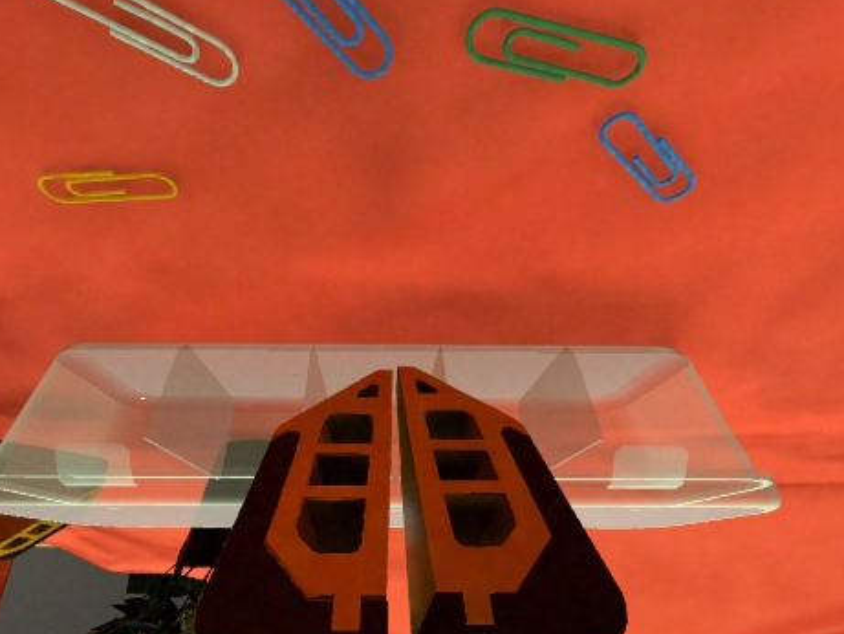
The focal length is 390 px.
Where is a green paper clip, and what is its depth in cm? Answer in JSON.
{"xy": [555, 26], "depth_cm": 6.8}
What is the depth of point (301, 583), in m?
0.06
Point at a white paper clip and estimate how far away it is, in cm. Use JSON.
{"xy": [138, 11], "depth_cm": 6.7}
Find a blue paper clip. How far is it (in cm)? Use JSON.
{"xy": [643, 131], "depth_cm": 8.5}
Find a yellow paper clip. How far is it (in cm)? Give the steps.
Position in the image: (112, 198)
Edge pixels: (40, 189), (173, 182)
Apparent span = √((173 − 40)² + (189 − 182)²) = 133 px
Physical span ≈ 3.5 cm
Depth = focal length × physical span / apparent span = 390 × 3.5 / 133 = 10.3 cm
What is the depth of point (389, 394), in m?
0.10
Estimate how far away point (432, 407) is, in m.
0.09
